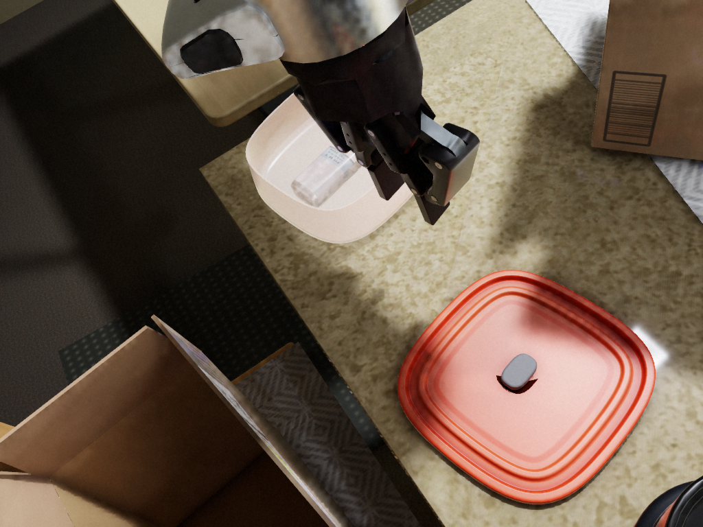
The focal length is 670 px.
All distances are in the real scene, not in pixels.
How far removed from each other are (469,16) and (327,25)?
47.3 centimetres

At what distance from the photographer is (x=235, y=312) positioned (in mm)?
1613

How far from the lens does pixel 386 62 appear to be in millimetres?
347

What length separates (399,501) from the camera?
69.2 centimetres

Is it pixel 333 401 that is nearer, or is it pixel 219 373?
pixel 219 373

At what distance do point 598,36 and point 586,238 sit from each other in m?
0.24

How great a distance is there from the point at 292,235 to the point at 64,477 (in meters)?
0.28

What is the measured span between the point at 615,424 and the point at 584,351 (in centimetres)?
5.8

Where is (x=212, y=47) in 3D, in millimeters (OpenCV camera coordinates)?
(-69, -107, 332)

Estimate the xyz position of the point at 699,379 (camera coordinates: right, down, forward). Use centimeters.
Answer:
(24.8, 8.2, 48.0)

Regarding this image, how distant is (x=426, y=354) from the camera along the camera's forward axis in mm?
530

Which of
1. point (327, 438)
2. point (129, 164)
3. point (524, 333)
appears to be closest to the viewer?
point (524, 333)

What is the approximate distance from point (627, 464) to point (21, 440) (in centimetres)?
42.9

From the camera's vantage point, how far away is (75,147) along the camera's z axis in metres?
2.06

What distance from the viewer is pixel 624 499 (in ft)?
1.47

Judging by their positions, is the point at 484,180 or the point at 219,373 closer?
the point at 219,373

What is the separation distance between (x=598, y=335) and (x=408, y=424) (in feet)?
0.52

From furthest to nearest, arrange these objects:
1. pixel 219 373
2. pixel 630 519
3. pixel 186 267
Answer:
pixel 186 267 > pixel 219 373 > pixel 630 519

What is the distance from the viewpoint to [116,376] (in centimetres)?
51.3

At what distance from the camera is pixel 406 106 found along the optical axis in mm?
374

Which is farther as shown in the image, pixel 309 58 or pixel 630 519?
pixel 630 519

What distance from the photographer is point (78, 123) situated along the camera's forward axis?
2114 millimetres

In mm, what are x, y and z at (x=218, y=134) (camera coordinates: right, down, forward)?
(-385, -375, 1954)
